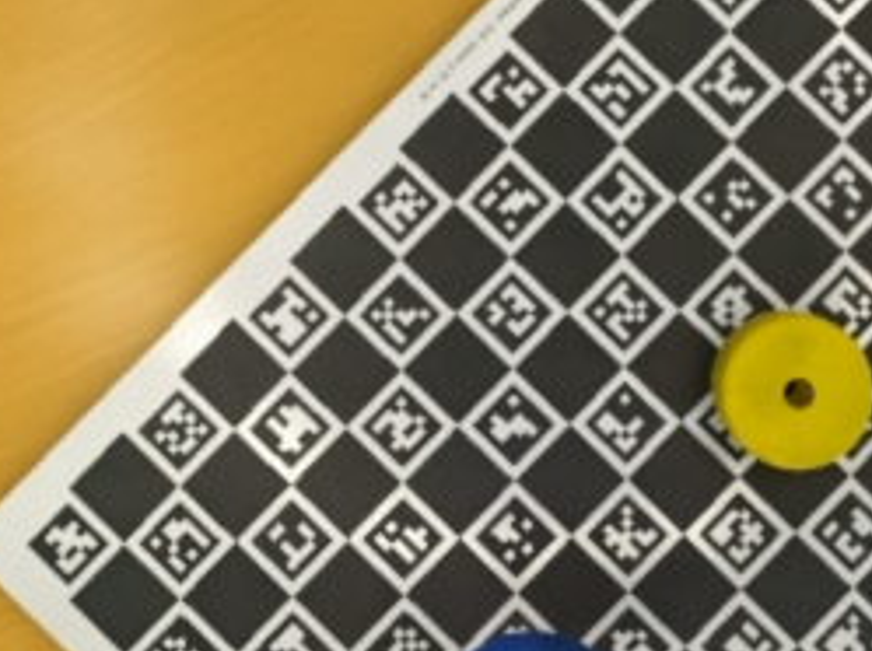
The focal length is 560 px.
the yellow disc near (772,435) width (real) = 4 cm
camera range to the yellow disc near (772,435) = 13 cm
